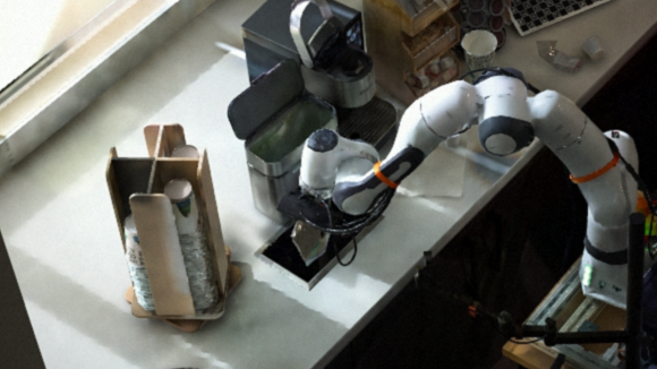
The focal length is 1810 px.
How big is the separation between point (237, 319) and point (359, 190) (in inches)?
18.33

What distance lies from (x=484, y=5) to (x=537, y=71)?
245 millimetres

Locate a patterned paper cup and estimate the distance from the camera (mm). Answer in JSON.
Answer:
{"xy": [475, 42], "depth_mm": 4572}

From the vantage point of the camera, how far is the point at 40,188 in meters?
4.619

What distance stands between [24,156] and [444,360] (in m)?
1.226

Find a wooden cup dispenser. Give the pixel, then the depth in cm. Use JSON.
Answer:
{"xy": [145, 188], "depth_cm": 409.7}

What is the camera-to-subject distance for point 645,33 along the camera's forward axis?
4.822m

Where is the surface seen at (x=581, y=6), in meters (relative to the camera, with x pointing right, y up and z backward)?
(0.684, 0.482, -4.892)

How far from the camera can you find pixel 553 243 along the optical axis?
197.84 inches

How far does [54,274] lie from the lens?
4429mm

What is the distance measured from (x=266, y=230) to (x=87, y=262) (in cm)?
44.5

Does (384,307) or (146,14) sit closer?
(384,307)

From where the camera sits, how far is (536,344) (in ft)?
14.113

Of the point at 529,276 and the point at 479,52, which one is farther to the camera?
the point at 529,276

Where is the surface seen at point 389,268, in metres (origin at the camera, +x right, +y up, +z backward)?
(0.146, -0.203, -4.361)

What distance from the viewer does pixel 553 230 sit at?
4.979m

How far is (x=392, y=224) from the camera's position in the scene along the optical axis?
4.452 meters

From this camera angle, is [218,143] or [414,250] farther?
[218,143]

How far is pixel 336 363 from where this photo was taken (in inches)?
169.48
